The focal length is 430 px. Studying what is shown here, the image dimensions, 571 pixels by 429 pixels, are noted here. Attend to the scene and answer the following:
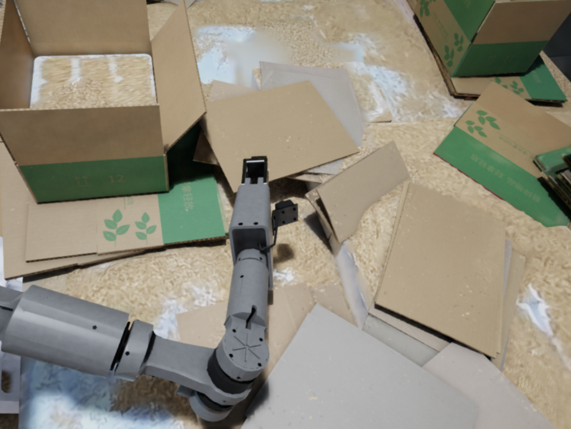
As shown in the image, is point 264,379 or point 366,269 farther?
point 366,269

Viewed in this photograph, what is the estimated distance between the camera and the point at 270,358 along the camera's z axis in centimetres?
52.3

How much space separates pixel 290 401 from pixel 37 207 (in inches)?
17.80

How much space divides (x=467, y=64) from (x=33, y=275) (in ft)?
3.106

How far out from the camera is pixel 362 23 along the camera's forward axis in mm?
1081

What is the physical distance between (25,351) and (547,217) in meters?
0.764

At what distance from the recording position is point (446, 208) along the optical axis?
2.233 feet

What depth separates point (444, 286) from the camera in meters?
0.588

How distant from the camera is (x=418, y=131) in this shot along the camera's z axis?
0.800 meters

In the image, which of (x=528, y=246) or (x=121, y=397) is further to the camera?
(x=528, y=246)

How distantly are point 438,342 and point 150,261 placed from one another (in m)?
0.412

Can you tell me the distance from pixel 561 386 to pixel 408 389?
238mm

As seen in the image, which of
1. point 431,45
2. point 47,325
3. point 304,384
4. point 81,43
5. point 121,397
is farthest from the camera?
point 431,45

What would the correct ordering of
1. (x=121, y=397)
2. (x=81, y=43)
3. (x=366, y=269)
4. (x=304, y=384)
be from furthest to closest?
(x=81, y=43) > (x=366, y=269) > (x=121, y=397) > (x=304, y=384)

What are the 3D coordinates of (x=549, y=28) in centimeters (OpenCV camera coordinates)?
(55.6, -39.1, 92.1)

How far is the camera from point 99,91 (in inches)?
26.19

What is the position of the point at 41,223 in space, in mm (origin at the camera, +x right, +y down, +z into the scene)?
(-353, 13, 603)

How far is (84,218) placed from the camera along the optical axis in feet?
2.033

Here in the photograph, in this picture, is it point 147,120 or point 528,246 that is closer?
point 147,120

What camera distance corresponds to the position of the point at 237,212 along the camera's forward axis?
0.484 meters

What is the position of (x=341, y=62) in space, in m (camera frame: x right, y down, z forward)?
(0.114, -0.309, 0.876)

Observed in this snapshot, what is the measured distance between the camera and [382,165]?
687 millimetres

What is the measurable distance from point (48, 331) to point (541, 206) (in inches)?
29.61
